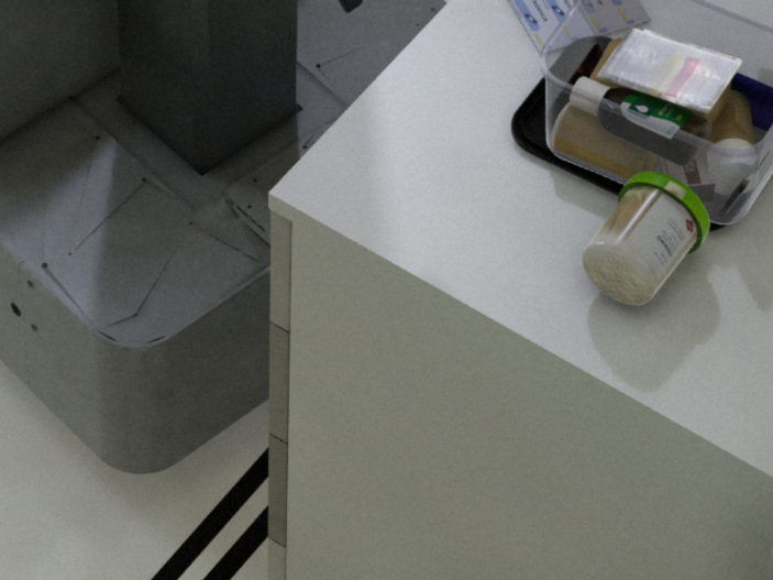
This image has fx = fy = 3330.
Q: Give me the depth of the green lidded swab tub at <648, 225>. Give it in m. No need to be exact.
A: That's 2.4 metres.
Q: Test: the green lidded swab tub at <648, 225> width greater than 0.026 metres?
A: Yes.
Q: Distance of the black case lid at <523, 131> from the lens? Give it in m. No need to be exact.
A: Somewhere near 2.5 metres.
